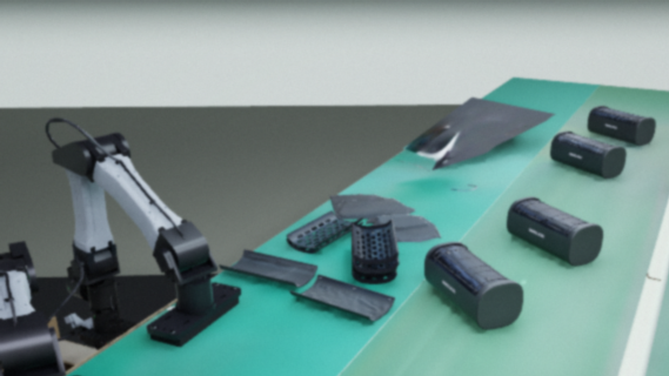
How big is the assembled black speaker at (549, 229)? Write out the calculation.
Physical size ≈ 22.3 cm
Edge pixels: (507, 211), (599, 251)
Size in the image = √((599 − 507)² + (251 − 211)²) = 100 px
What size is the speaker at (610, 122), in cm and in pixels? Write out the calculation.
Physical size ≈ 22.2 cm
Edge pixels: (588, 117), (653, 133)
Size in the image = √((653 − 588)² + (133 − 117)²) = 67 px
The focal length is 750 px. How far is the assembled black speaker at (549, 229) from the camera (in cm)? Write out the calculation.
Depth = focal length × physical size ÷ size in the image = 750 × 22.3 ÷ 100 = 167.2 cm
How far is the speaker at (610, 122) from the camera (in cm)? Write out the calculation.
Depth = focal length × physical size ÷ size in the image = 750 × 22.2 ÷ 67 = 248.5 cm
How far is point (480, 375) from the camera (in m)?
1.214
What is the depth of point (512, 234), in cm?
172.5
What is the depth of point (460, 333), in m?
1.337
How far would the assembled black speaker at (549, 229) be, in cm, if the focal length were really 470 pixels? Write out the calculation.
Depth = focal length × physical size ÷ size in the image = 470 × 22.3 ÷ 100 = 104.8 cm
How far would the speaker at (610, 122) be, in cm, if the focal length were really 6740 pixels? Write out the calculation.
Depth = focal length × physical size ÷ size in the image = 6740 × 22.2 ÷ 67 = 2233.3 cm
